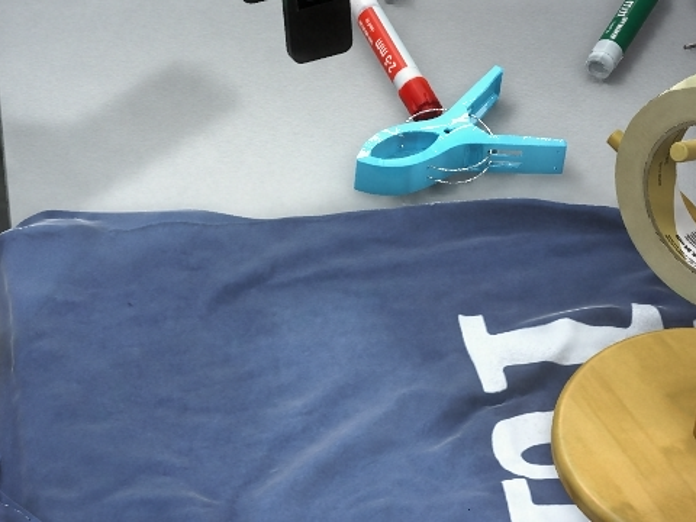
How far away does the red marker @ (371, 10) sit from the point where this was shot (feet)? 5.0 feet
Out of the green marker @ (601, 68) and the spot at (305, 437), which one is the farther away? the green marker @ (601, 68)
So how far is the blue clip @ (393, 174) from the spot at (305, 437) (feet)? 0.7 feet
